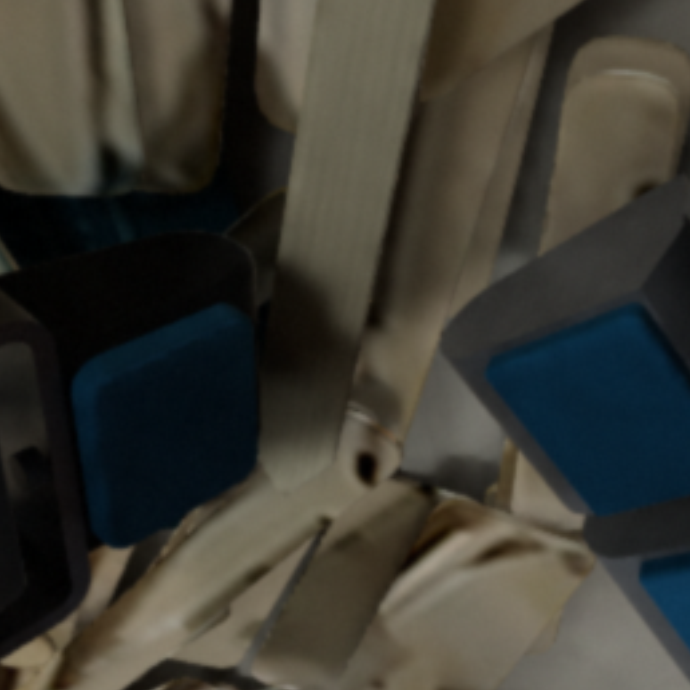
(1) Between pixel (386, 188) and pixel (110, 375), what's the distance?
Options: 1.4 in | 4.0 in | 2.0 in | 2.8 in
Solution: 1.4 in
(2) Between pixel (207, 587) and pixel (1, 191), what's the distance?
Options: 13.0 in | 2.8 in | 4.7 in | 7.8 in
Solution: 2.8 in
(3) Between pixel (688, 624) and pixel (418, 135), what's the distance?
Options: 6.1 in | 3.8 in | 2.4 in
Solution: 2.4 in
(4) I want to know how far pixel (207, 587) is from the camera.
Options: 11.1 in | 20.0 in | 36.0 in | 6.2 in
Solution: 6.2 in
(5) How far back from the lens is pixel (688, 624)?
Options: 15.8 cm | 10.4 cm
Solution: 10.4 cm
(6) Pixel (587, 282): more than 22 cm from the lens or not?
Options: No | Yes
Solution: No
